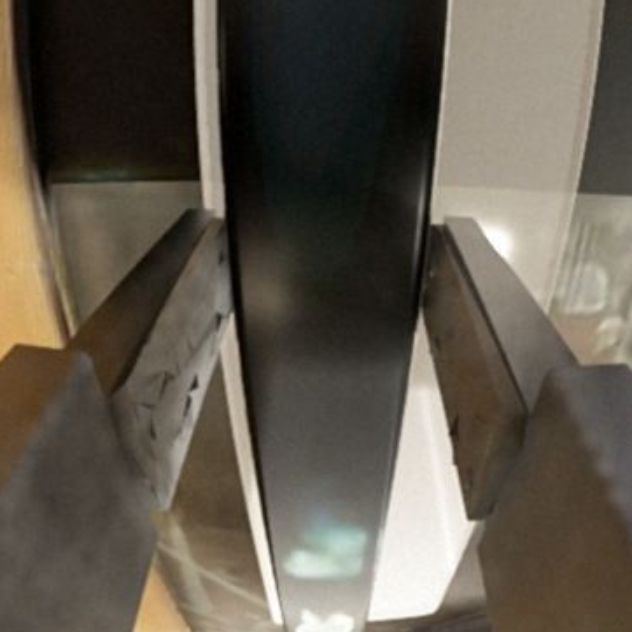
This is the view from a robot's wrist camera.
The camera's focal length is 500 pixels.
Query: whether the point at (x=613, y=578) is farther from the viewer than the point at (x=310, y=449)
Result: No.
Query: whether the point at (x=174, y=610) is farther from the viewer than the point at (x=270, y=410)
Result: Yes.
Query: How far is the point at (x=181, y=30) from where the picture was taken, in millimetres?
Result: 71
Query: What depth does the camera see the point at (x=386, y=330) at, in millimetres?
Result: 69
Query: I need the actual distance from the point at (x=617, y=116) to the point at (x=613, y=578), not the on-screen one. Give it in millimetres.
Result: 83
